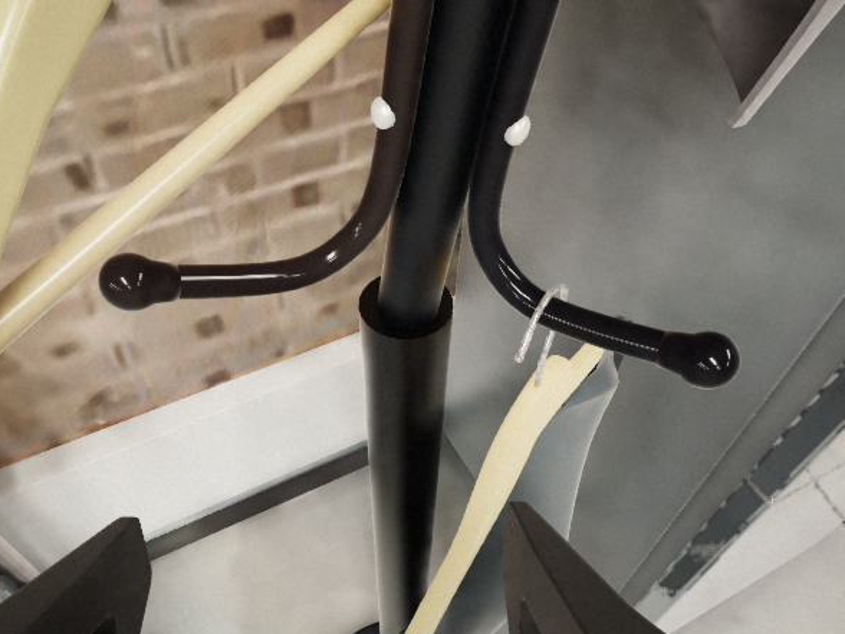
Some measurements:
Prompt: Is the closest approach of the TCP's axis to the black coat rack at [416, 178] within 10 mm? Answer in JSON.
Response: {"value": false}

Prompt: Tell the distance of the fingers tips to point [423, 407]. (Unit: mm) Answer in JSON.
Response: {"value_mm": 285}

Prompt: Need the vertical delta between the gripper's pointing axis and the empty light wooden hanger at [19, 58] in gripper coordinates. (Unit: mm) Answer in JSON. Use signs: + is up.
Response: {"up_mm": 66}

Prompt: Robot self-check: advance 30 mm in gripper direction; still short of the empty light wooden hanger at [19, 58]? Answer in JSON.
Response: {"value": true}

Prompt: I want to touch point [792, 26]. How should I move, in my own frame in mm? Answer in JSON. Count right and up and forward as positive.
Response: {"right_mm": 190, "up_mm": 56, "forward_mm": 248}

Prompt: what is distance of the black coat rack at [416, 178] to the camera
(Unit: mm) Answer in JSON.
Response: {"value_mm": 277}

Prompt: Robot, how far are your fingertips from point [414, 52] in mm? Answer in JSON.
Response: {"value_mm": 180}

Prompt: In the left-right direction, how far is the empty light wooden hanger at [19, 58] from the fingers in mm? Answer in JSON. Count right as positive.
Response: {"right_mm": -59}

